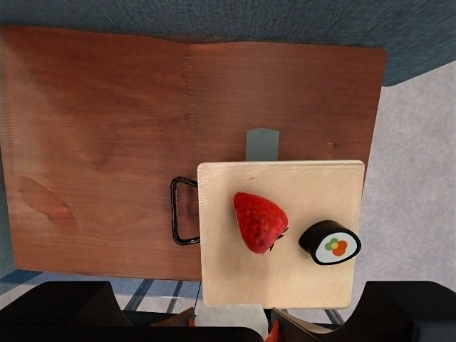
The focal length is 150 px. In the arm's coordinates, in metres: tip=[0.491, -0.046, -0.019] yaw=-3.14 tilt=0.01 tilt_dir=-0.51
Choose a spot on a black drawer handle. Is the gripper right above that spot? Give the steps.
Black drawer handle: pixel (183, 243)
Spot straight below the gripper: (231, 278)
Gap right in the picture ≈ -0.070 m
Gap up in the picture ≈ -0.006 m (as if seen from straight overhead; perspective puts the point's pixel above the landing spot)
Picture right, in the arm's axes = (cos(yaw), sin(yaw)) = (cos(-3.14), sin(-3.14)) = (-1.000, -0.002)
Picture up, in the arm's axes = (-sin(yaw), cos(yaw)) = (0.002, -1.000)
Move = gap right × picture right + gap up × picture up = -0.070 × (-1.000, -0.002) + (-0.006) × (0.002, -1.000) = (0.070, 0.006) m
Target = tip + move = (0.491, -0.046) + (0.070, 0.006) = (0.561, -0.040) m
Distance to move = √(0.070² + 0.006²) = 0.070 m
Lined up (within 0.02 m)? 0.070 ≥ 0.02, so no
